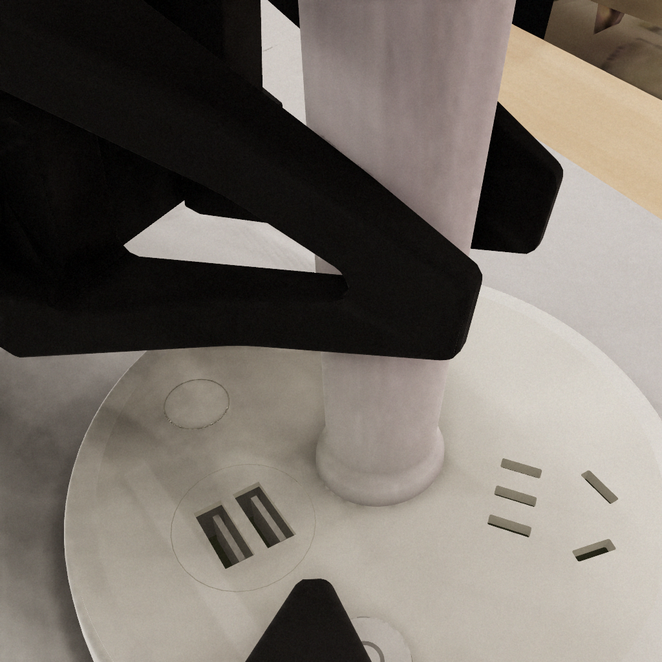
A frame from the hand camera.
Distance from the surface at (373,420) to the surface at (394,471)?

Around 1.6 centimetres.

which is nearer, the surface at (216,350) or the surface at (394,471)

The surface at (394,471).

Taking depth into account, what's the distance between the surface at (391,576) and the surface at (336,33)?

Around 8.7 centimetres.

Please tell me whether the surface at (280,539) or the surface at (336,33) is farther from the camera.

The surface at (280,539).

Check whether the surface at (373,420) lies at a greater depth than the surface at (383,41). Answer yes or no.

Yes.

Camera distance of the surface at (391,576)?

Around 12.6 centimetres.

